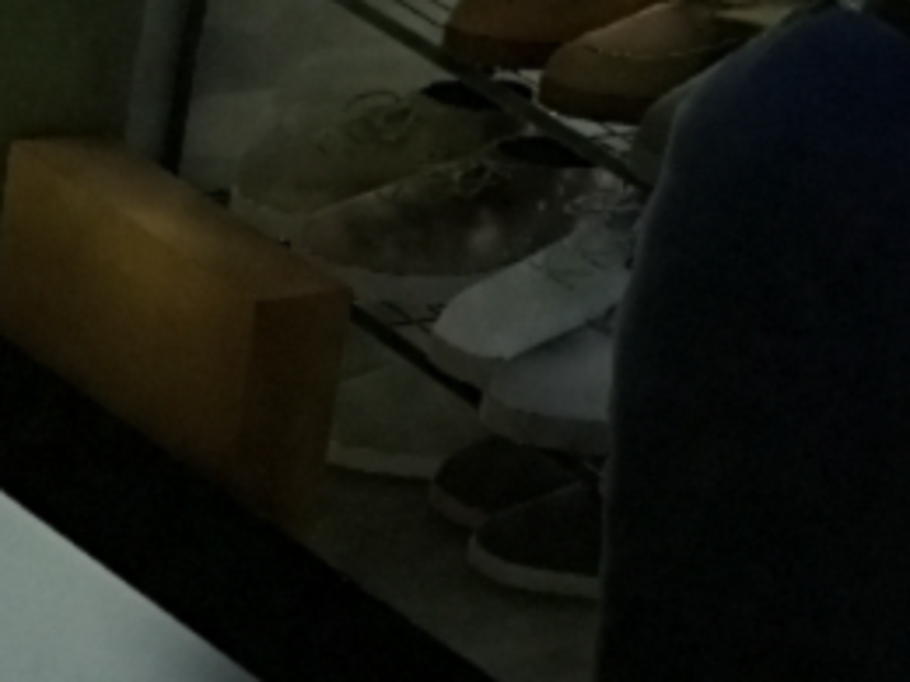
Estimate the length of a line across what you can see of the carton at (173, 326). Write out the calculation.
Actual size ≈ 15.3 cm
Endpoints: (115, 414), (244, 220)
Apparent size = √((244 − 115)² + (414 − 220)²) = 233 px
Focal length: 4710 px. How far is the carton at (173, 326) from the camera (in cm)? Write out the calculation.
Distance from the camera = focal length × actual size / apparent size = 4710 × 15.3 / 233 = 309.3 cm
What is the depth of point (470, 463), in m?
3.277
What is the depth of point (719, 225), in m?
2.650
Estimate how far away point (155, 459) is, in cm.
305.6
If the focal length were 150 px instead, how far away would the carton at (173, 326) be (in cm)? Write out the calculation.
Distance from the camera = focal length × actual size / apparent size = 150 × 15.3 / 233 = 9.8 cm
